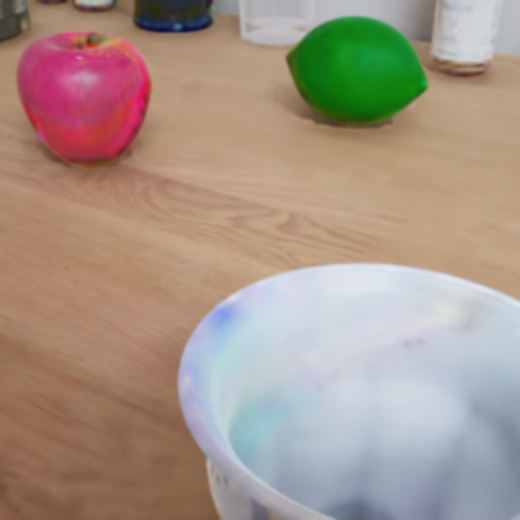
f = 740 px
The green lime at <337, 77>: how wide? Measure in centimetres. 7.4 cm.
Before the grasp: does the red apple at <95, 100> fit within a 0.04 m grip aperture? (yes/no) No.
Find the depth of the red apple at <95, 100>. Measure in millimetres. 389 mm.
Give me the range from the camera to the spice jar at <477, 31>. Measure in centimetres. 56.0 cm.
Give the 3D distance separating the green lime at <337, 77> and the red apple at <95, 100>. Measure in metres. 0.153 m.
